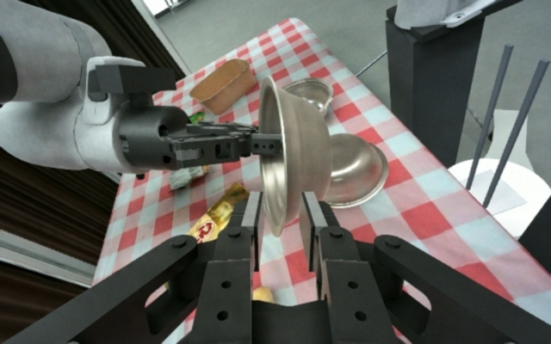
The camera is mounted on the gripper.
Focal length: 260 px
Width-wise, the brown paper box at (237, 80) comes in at 15.4 centimeters.
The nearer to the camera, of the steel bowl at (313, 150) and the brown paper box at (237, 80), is the steel bowl.
